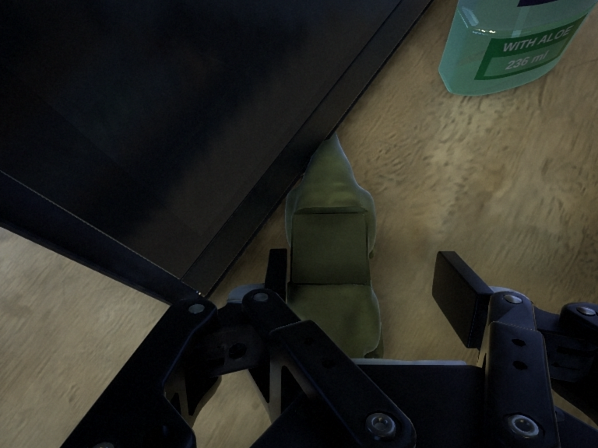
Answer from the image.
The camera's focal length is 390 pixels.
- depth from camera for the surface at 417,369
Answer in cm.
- I'd say 9.4 cm.
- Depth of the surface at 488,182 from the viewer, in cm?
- It's roughly 22.0 cm from the lens.
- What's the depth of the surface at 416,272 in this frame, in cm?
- Approximately 20.6 cm.
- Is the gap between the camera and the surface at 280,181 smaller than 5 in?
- No
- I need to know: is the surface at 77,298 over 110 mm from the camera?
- Yes
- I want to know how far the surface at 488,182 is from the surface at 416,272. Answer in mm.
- About 67 mm.
